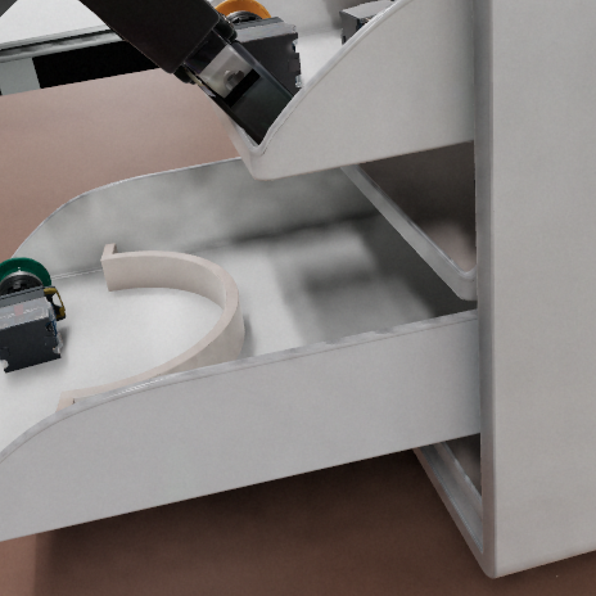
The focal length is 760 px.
The actual distance between the spot at pixel <130, 465> and the green push button switch at <23, 301> is close to 16.9 cm.
Seen from the camera, of the spot at pixel <447, 492> and the spot at pixel <508, 143> the further one is the spot at pixel <447, 492>.
From the viewpoint of this photo, the spot at pixel <130, 465> is 30.8 cm away.
Measured point to point, the spot at pixel <360, 112> and the spot at pixel <447, 492> are 22.8 cm apart.
